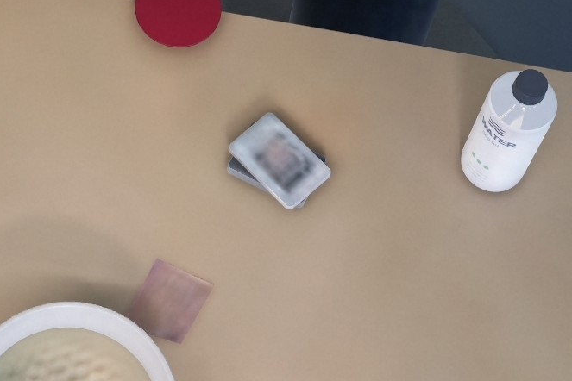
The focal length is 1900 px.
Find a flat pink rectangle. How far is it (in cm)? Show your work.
Pixel: (176, 300)
Endpoints: (151, 335), (185, 271)
Size in the image = sqrt((185 - 151)^2 + (335 - 271)^2) = 72 px
Actual size ≈ 7.4 cm
Distance = focal length * actual size / size in the image = 1900 * 7.4 / 72 = 195.3 cm
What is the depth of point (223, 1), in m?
2.839
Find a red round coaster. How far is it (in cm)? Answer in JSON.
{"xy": [157, 15], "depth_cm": 201.3}
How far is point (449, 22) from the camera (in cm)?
283.2
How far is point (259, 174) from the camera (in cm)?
192.6
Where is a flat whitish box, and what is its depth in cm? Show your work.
Pixel: (299, 175)
Endpoints: (247, 128), (311, 192)
Size in the image = sqrt((311 - 247)^2 + (192 - 128)^2) = 91 px
Actual size ≈ 9.3 cm
Distance = focal length * actual size / size in the image = 1900 * 9.3 / 91 = 194.2 cm
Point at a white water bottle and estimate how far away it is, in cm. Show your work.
Pixel: (482, 159)
Endpoints: (477, 118), (538, 146)
Size in the image = sqrt((538 - 477)^2 + (146 - 118)^2) = 67 px
Actual size ≈ 6.5 cm
Distance = focal length * actual size / size in the image = 1900 * 6.5 / 67 = 184.3 cm
